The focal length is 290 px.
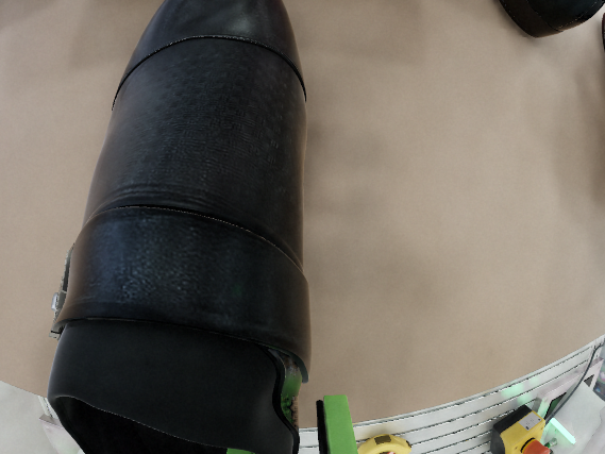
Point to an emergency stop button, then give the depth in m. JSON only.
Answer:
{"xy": [507, 435], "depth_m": 0.276}

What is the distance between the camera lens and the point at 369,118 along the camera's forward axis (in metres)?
0.136

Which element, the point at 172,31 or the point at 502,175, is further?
the point at 502,175

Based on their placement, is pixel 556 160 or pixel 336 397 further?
pixel 556 160

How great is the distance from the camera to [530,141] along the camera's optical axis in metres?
0.146

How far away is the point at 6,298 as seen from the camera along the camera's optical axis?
0.120m

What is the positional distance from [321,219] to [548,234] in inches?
6.49

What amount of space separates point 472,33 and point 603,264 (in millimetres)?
235

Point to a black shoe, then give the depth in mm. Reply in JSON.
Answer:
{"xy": [220, 273], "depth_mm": 46}

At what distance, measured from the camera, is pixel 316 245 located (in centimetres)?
13.7

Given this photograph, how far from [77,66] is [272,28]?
131 mm

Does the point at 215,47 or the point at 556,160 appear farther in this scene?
the point at 556,160

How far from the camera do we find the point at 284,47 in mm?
91

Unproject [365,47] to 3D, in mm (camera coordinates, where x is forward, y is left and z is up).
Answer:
(133, -34, 98)

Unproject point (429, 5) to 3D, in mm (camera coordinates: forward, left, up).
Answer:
(135, -82, 143)

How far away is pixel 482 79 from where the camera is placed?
0.140 meters

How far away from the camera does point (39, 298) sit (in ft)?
0.406

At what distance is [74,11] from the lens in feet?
0.373

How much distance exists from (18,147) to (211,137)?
17.4 cm
